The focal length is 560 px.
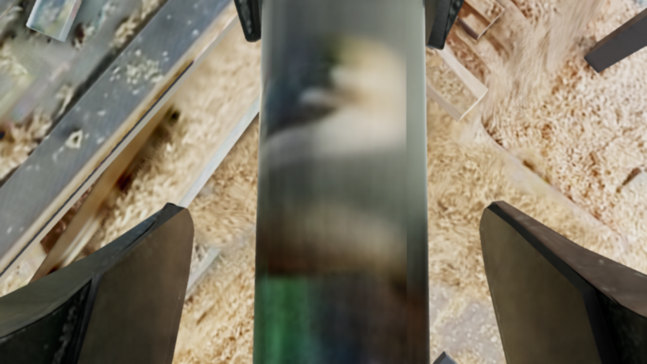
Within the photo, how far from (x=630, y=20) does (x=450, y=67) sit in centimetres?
34.6

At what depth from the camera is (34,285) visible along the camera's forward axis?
96mm

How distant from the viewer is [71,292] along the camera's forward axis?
3.66 inches

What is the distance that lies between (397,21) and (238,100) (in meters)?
0.302

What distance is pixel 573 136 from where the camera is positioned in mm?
1098

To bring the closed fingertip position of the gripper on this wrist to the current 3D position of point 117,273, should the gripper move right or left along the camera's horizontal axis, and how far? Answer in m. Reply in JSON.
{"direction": "left", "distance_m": 0.040}

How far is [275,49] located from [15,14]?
13.36 inches

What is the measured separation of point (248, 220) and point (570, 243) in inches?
34.83

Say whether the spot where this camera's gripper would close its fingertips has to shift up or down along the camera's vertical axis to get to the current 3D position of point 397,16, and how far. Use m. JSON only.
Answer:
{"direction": "up", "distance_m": 0.047}

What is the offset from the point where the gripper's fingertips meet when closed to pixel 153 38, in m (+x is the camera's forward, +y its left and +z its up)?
(0.241, 0.119, 0.103)

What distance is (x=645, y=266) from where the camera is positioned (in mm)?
1056

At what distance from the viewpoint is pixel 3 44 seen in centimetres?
39.6

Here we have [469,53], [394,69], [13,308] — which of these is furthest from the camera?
[469,53]

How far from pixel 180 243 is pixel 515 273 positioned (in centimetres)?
8.1

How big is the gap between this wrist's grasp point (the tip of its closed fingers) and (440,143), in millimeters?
921

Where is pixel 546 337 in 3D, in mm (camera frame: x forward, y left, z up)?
(107, -42, -29)

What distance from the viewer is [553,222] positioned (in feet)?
3.446

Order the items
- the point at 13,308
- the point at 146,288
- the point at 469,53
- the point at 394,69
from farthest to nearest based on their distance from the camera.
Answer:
the point at 469,53 → the point at 394,69 → the point at 146,288 → the point at 13,308

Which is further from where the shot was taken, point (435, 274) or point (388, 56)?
point (435, 274)

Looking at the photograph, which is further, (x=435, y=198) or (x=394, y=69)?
(x=435, y=198)

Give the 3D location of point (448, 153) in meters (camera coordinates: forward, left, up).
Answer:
(1.048, -0.234, 0.052)

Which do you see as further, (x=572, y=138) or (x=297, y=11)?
(x=572, y=138)

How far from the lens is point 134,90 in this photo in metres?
0.385

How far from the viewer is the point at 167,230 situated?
0.429 feet

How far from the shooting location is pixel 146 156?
466 millimetres

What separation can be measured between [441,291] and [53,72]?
82.3cm

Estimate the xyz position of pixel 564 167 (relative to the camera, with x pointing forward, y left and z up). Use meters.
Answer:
(1.077, -0.462, 0.027)
